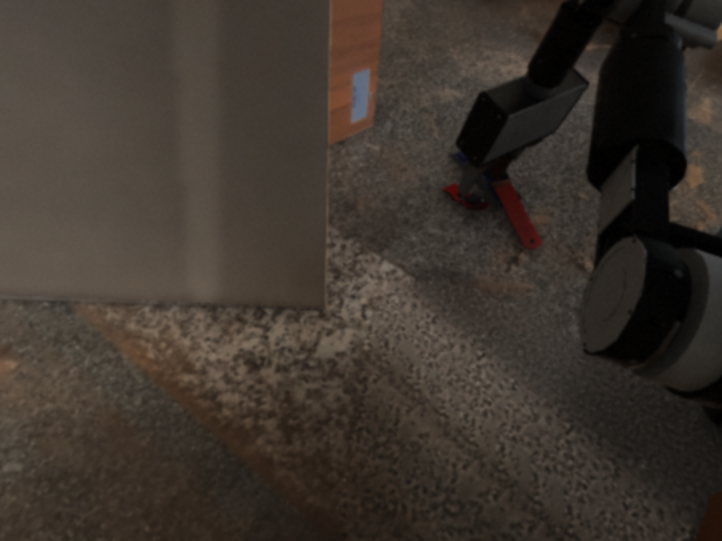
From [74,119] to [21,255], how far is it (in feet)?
0.671

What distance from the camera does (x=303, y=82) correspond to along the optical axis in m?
0.432

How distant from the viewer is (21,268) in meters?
0.584

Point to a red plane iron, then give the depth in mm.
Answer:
[521,228], 729 mm

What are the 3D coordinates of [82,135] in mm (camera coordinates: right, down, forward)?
(-254, -123, 467)

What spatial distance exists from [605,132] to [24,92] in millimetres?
469

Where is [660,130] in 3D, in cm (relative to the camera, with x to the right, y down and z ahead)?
(19.7, -9.2, 33.9)

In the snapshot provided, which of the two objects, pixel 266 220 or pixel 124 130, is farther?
pixel 266 220

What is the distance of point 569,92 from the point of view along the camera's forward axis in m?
0.588

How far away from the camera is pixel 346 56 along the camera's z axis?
0.738 metres

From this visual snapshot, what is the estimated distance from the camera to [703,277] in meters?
0.278

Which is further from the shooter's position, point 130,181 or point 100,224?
point 100,224

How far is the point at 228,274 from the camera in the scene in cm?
59.0

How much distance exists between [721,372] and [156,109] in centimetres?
45.5

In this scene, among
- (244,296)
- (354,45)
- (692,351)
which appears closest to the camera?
(692,351)

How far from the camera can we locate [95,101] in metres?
0.445

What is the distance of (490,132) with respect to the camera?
57.2cm

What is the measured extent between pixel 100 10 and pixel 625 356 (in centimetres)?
44.0
